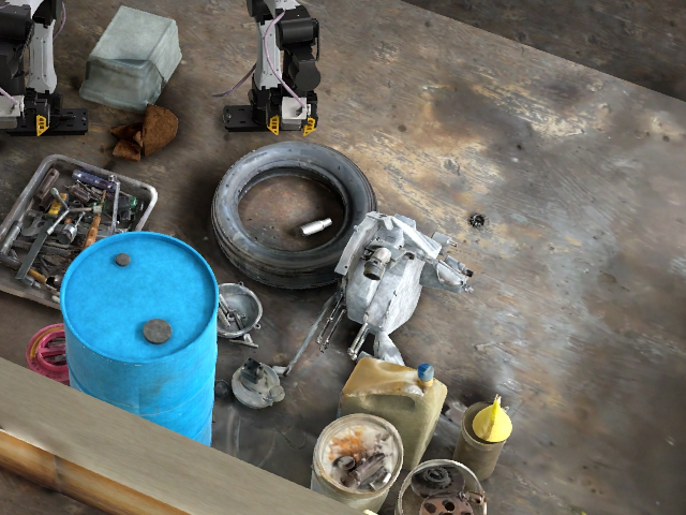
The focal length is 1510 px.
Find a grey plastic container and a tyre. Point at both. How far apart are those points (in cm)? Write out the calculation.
Grey plastic container: pixel (142, 41), depth ~ 369.2 cm
Tyre: pixel (359, 196), depth ~ 352.8 cm
Difference in the image plane ~ 64.9 cm
Depth difference = 369.2 - 352.8 = 16.4 cm
Straight-line distance = sqrt(difference in the image plane**2 + depth difference**2) = sqrt(64.9**2 + 16.4**2) = 66.9 cm
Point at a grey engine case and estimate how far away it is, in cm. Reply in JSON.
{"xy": [386, 278], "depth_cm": 325.4}
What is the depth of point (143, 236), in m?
2.849
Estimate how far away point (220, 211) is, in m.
3.480
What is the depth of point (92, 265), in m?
2.811
